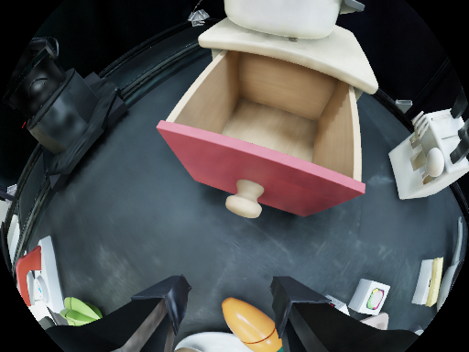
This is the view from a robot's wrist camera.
lateral correction for point [317, 262]: Right
left/right shift for point [269, 192]: 2.7 centimeters right
L/R offset from the jaws to point [410, 154]: 23.1 centimeters right
axial distance tip to point [410, 154]: 6.0 centimeters
point [317, 262] forward separation from the jaw tips along the tool axis: 6.2 centimeters
forward gap from the jaw tips along the tool axis to point [269, 192]: 4.2 centimeters
